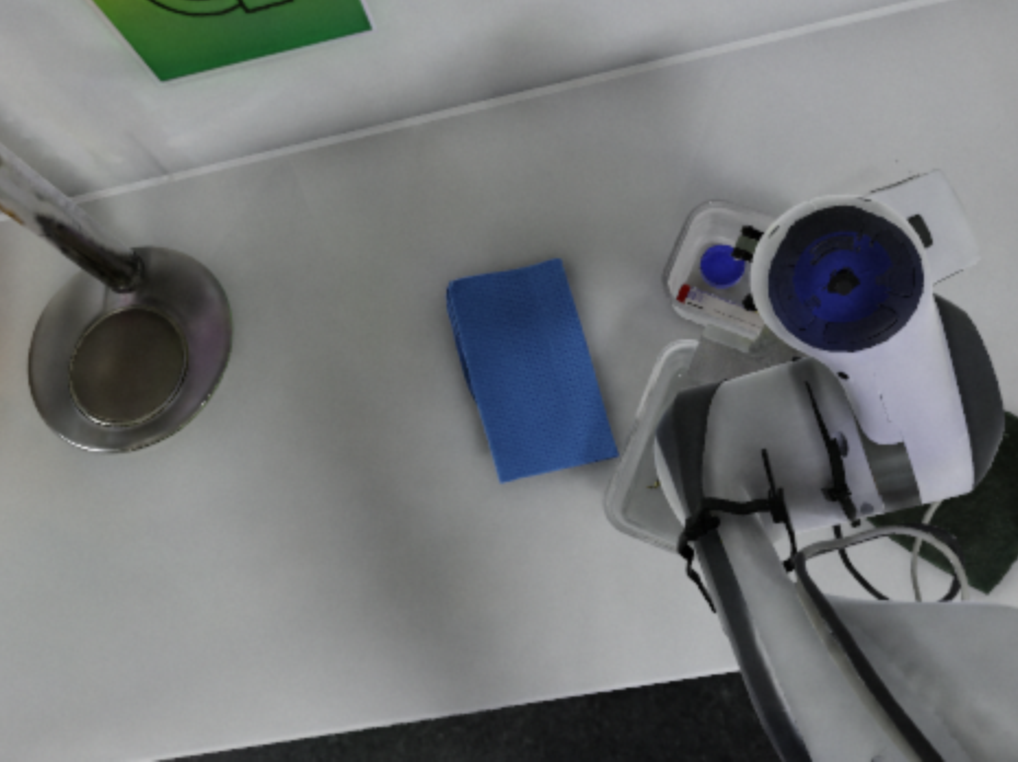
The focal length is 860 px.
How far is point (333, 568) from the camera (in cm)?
77.3
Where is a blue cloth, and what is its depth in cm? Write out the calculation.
Pixel: (530, 382)
Edges: (500, 272), (557, 470)
Size in the image = √((557 − 500)² + (470 − 272)²) = 206 px
Real size ≈ 19.4 cm
Depth = focal length × real size ÷ size in the image = 860 × 19.4 ÷ 206 = 81.0 cm
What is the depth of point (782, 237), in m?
0.43
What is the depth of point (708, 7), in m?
0.80
